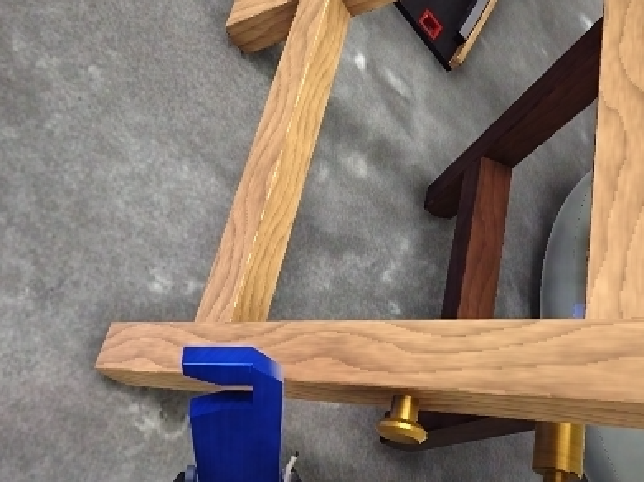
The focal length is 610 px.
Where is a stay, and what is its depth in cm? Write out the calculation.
Position in the image: (223, 463)
Edges: (194, 456), (280, 456)
Span in pixels = 280 - 194 = 86 px
Physical span: about 1.6 cm
Depth = focal length * physical span / span in pixels = 610 * 1.6 / 86 = 11.3 cm
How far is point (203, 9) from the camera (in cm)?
25.4
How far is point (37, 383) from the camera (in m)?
0.190
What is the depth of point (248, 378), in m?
0.097
